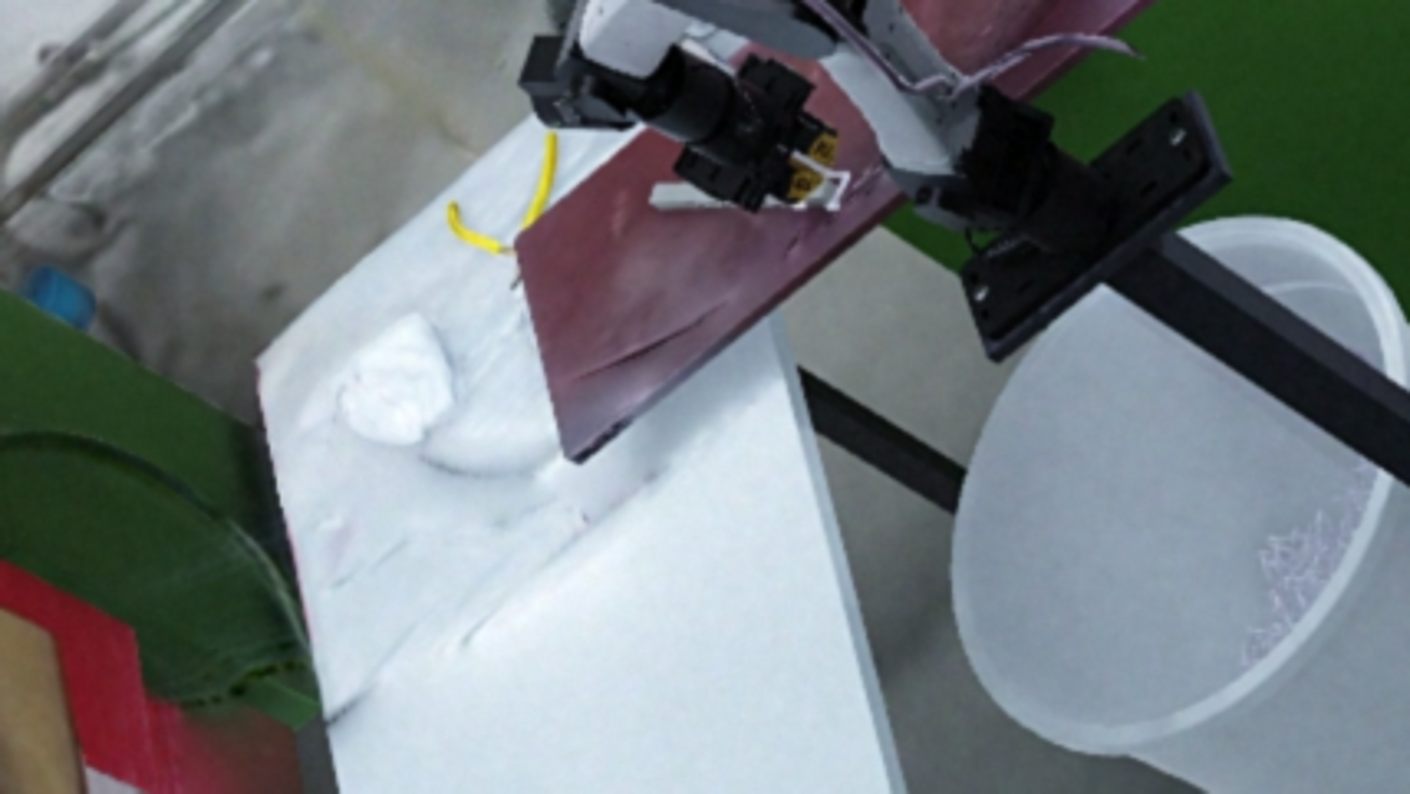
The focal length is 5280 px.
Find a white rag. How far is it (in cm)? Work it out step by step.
Pixel: (423, 390)
Endpoints: (357, 431), (449, 339)
Span in the image = √((449 - 357)² + (431 - 339)²) = 130 px
True span ≈ 10.2 cm
Depth = focal length × true span / span in the image = 5280 × 10.2 / 130 = 414.3 cm
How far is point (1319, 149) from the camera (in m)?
4.085
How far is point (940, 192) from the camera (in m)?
3.422
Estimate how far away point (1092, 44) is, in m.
3.449
